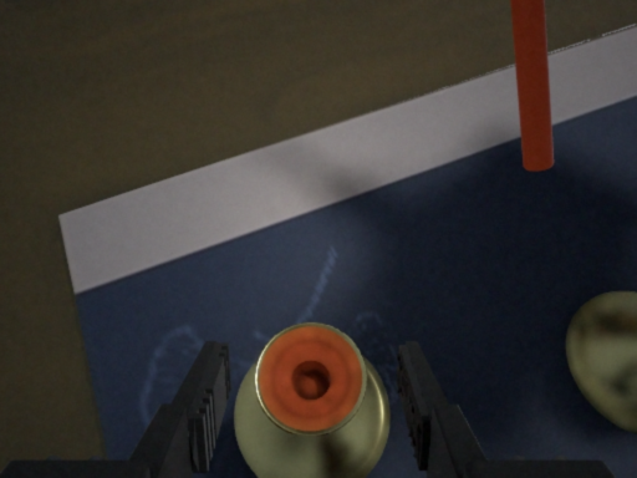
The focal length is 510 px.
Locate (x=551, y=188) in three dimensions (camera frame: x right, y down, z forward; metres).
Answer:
(0.126, -0.027, 0.273)

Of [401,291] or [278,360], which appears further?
[401,291]

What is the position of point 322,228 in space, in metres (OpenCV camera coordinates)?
(0.002, -0.005, 0.261)

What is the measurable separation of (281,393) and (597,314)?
16.1cm

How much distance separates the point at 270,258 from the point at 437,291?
0.273ft

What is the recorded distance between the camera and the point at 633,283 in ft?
0.813

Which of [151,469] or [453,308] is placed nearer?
[151,469]

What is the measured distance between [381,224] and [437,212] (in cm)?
3.1

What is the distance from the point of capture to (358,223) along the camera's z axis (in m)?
0.262

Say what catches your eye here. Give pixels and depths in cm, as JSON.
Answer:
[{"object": "orange candle", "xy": [536, 57], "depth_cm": 18.5}, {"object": "brass candle holder", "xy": [315, 391], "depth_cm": 16.8}]

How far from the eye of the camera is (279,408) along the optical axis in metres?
0.154

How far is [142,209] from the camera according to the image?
26.6 cm

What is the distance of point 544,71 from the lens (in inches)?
7.38

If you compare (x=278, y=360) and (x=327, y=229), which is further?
(x=327, y=229)

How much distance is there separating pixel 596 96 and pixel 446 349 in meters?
0.188

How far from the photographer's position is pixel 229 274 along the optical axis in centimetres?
24.9

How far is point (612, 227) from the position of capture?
262 mm

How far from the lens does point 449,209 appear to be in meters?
0.267
